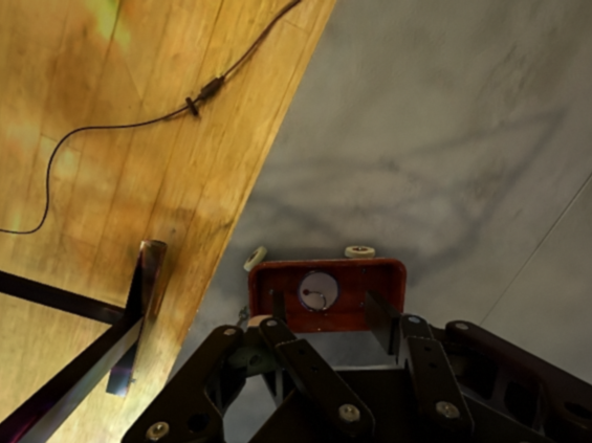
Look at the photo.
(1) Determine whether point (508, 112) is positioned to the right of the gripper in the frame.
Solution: yes
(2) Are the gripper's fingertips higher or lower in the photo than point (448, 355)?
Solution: The gripper's fingertips are higher in the photo.
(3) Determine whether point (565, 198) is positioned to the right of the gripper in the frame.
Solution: yes
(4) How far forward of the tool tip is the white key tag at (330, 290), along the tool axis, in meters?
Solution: 0.015m forward.
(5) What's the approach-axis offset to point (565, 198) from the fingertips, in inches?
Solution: About 1.6in.
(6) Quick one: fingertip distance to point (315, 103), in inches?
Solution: About 5.3in straight-line.
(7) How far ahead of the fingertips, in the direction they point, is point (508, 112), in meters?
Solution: Around 0.040m forward.
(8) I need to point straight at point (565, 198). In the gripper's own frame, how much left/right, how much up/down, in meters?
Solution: It's 0.190m right and 0.064m up.
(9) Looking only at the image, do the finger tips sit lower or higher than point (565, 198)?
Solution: In the image, the finger tips appear lower than point (565, 198).
